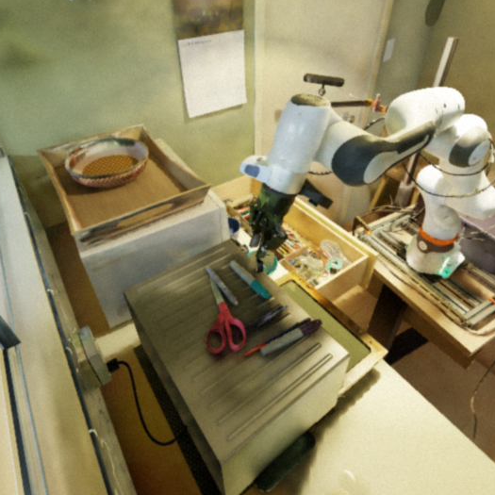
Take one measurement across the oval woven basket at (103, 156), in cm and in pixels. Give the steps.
Real span ≈ 24.7 cm
Edges: (65, 162), (148, 162)
Apparent span = 148 - 65 = 83 px
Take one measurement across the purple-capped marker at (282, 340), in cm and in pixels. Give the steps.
Real span ≈ 8.9 cm
Edges: (261, 351), (301, 331)
Apparent span = sqrt((301 - 261)^2 + (351 - 331)^2) = 45 px
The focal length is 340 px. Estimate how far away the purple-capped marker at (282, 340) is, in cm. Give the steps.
Depth = focal length * real span / apparent span = 340 * 8.9 / 45 = 67.2 cm
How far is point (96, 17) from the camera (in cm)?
109.4
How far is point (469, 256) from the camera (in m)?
1.32
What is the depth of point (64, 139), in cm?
122.3
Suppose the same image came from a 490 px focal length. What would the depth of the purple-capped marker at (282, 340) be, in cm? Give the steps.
Depth = focal length * real span / apparent span = 490 * 8.9 / 45 = 96.9 cm
